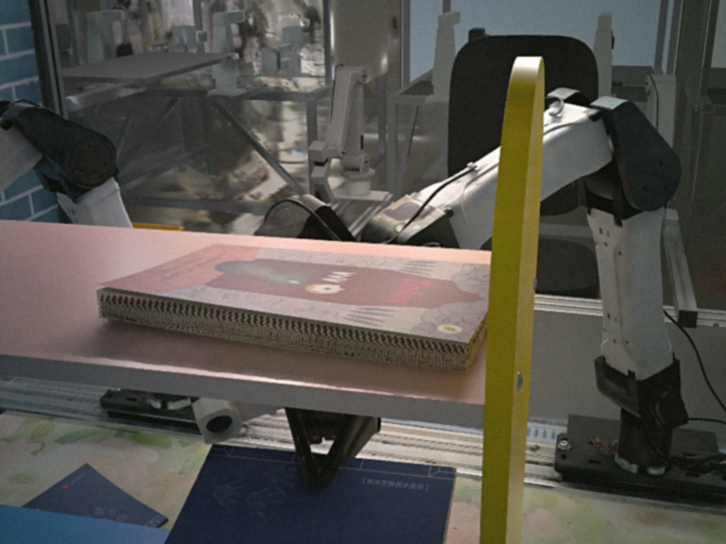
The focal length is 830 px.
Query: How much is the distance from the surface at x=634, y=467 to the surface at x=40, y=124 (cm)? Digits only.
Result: 75.4
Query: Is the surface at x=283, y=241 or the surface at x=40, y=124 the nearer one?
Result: surface at x=283, y=241
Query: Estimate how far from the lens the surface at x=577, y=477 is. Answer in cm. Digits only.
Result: 98.2
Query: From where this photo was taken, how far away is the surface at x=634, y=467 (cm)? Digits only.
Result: 95.2
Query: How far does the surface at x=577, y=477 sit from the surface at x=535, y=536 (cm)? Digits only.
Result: 11.9
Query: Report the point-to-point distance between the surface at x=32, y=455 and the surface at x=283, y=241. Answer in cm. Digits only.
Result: 66.5
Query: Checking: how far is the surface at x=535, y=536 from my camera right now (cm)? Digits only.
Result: 89.4
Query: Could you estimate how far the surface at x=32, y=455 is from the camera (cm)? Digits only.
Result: 106.0
